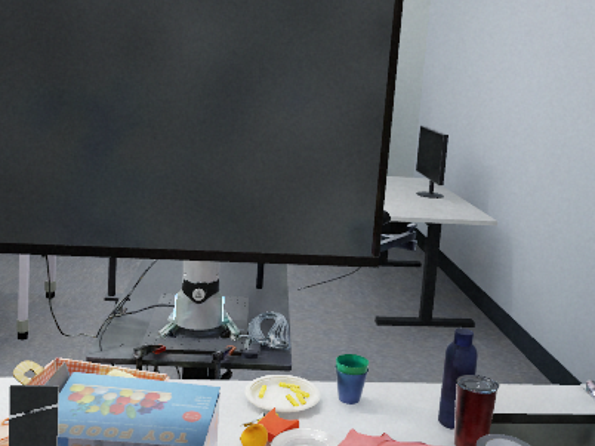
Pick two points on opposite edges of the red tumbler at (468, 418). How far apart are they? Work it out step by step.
Physical size ≈ 7.7 cm
Edges: (454, 416), (491, 422)
Size in pixels = sqrt((491 - 454)^2 + (422 - 416)^2) = 37 px
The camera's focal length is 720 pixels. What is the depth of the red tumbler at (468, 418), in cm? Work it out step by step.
Depth = focal length * physical size / size in pixels = 720 * 7.7 / 37 = 149.8 cm
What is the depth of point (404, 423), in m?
1.632
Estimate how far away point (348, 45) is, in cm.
104.1
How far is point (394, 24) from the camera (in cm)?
105.3
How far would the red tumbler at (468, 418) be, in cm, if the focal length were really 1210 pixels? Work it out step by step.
Depth = focal length * physical size / size in pixels = 1210 * 7.7 / 37 = 251.8 cm
